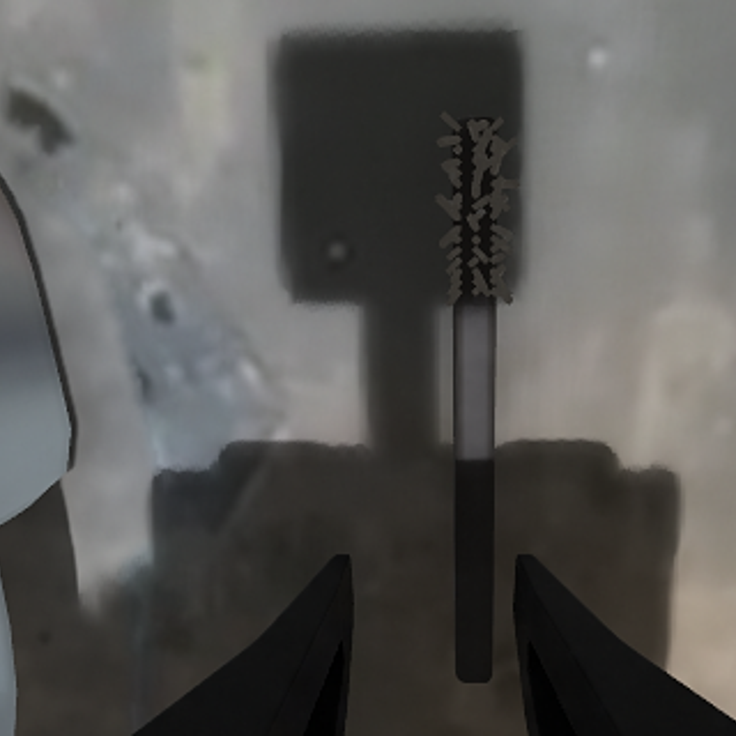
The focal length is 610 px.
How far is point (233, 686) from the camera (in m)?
0.067
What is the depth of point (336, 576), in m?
0.099
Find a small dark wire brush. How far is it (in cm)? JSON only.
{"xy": [474, 428], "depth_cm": 11.1}
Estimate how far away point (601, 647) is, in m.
0.075
